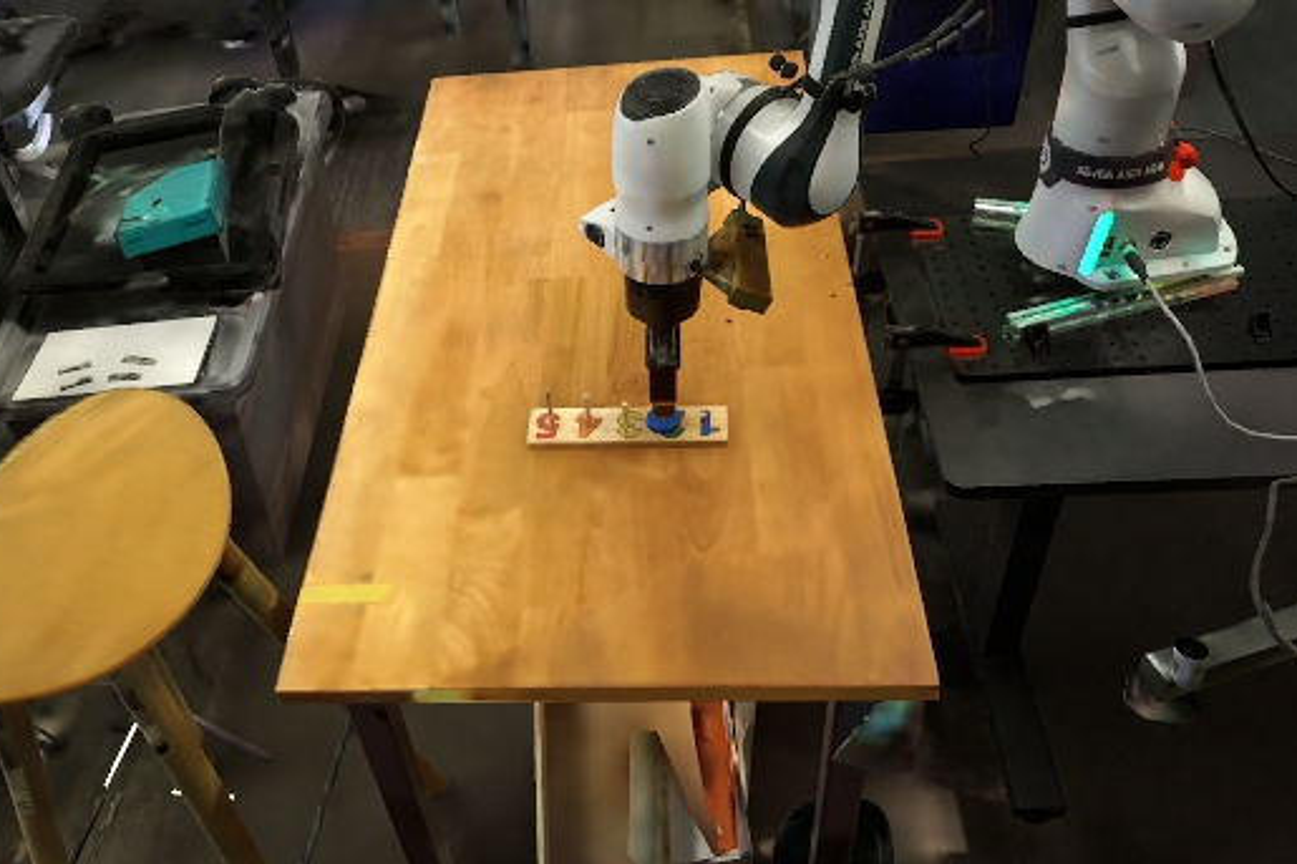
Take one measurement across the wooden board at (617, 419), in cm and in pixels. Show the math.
Real span: about 21.6 cm
Endpoints: (529, 419), (727, 419)
Span in the image = 727 - 529 = 198 px
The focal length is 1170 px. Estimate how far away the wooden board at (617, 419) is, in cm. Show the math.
Distance from the camera = focal length * real span / span in the image = 1170 * 21.6 / 198 = 127.6 cm
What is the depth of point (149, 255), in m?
1.995
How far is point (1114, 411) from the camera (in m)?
1.217
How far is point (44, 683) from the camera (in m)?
1.053
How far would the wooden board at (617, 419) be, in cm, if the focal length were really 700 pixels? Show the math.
Distance from the camera = focal length * real span / span in the image = 700 * 21.6 / 198 = 76.4 cm
